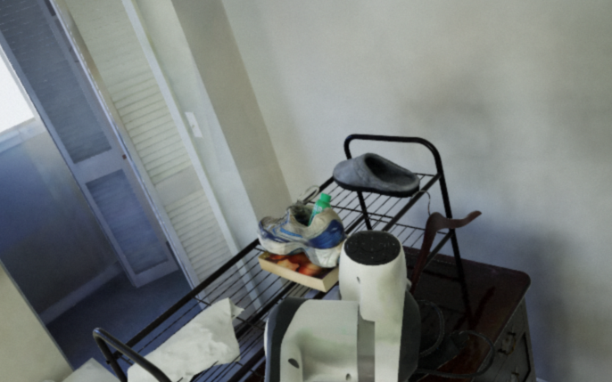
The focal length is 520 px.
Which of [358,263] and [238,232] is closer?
[358,263]

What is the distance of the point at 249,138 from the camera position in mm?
2138

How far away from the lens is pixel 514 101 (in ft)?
4.529

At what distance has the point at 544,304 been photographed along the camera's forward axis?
1678mm

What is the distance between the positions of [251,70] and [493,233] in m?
1.102

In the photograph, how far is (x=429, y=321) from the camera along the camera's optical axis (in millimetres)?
1295

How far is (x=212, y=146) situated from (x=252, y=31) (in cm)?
50.1

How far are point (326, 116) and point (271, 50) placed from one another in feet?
1.054

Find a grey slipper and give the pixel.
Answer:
(364, 166)

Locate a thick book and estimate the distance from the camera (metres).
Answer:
(309, 273), 1.026 metres

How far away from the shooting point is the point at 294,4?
1.722 m

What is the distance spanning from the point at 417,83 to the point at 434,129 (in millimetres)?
156

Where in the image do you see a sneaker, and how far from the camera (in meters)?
[326,239], 1.001 meters

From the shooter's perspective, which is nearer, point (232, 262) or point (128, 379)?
point (128, 379)

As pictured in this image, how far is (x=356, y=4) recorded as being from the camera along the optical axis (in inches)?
61.25

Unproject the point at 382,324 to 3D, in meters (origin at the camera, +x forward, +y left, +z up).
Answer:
(0.582, -0.085, -0.149)

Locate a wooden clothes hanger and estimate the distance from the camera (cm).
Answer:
(437, 224), 125.4 cm

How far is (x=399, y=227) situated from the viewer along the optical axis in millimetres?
1960

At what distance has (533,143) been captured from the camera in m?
1.408

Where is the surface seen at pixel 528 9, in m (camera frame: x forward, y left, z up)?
(1.231, -0.530, 0.433)

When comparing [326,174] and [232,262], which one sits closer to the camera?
[232,262]
